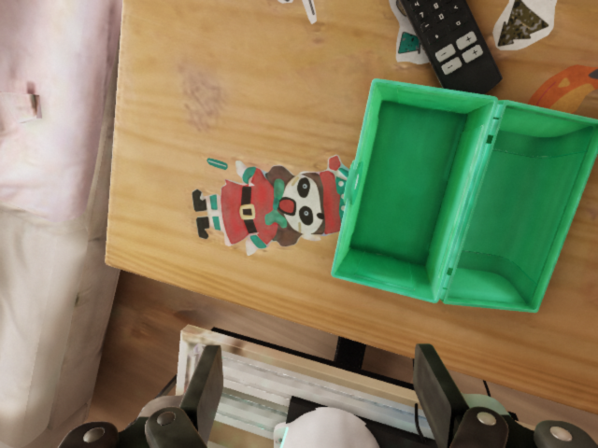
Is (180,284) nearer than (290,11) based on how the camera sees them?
No

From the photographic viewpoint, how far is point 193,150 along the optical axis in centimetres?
34.6

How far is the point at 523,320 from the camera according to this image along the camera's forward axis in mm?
308

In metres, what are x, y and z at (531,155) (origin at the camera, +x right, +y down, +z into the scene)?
(0.171, -0.051, 0.278)

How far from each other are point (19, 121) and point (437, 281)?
3.772 ft

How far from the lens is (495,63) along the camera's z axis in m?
0.264

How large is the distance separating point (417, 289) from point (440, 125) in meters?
0.126

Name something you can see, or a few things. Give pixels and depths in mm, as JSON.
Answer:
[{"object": "green box", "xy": [470, 163], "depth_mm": 244}]

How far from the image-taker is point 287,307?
1.172 ft

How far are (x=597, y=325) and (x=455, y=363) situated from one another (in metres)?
0.112

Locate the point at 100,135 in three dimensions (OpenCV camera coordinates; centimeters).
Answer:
(-61.1, -27.2, 115.9)

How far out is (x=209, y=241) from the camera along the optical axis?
362 mm

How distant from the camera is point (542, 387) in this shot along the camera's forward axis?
0.316 metres

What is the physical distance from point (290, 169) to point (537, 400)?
142.1cm

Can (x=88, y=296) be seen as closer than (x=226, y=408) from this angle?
No

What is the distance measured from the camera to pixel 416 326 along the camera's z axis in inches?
13.04

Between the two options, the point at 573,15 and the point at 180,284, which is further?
the point at 180,284

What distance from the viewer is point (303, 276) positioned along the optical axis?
1.137 feet
